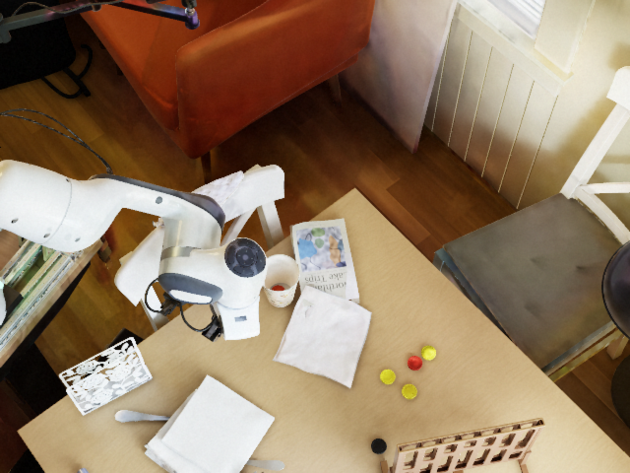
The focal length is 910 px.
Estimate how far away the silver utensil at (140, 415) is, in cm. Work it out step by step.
Real size ≈ 10.1 cm
Edges: (115, 415), (165, 415)
Size in pixels = 165 − 115 = 50 px
Distance from the camera = focal length × real size / size in pixels = 910 × 10.1 / 50 = 183.8 cm
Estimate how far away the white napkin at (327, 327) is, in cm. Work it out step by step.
Real size ≈ 17.4 cm
Edges: (311, 373), (339, 296)
Size in pixels = √((339 − 311)² + (373 − 296)²) = 82 px
Distance from the camera = focal length × real size / size in pixels = 910 × 17.4 / 82 = 193.1 cm
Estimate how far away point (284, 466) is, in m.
1.791
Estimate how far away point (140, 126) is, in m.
3.117
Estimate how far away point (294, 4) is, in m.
2.456
